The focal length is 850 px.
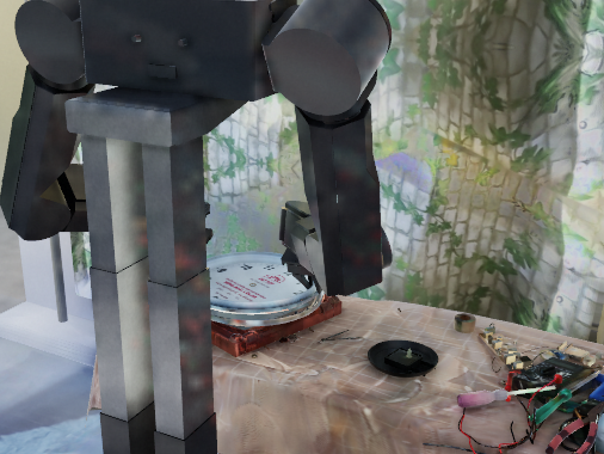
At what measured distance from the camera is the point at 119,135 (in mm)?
1009

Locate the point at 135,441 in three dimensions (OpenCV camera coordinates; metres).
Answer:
(-0.236, 0.303, 1.188)

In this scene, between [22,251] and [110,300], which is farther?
[22,251]

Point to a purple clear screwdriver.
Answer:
[500,396]

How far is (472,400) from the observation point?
4.640ft

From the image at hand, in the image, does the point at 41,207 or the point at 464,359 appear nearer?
the point at 41,207

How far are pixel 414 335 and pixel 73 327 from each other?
51.80 inches

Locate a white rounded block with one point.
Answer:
(602,441)

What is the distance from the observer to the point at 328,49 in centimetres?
96.6

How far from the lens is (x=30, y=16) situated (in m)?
1.15

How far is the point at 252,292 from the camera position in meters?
1.71

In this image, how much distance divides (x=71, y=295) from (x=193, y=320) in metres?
1.70

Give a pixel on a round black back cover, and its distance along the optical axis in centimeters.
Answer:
(386, 367), 154.7 centimeters

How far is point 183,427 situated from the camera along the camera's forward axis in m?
1.12

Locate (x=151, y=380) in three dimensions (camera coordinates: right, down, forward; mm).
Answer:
(-216, 219, 1203)

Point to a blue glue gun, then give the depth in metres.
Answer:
(603, 388), 1.443 metres

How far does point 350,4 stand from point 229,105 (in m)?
0.20

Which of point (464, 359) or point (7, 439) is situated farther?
point (7, 439)

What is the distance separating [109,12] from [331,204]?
37.7 cm

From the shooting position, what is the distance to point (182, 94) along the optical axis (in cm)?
106.2

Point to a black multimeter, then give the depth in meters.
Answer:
(569, 370), 1.485 meters

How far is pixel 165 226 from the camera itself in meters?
1.03
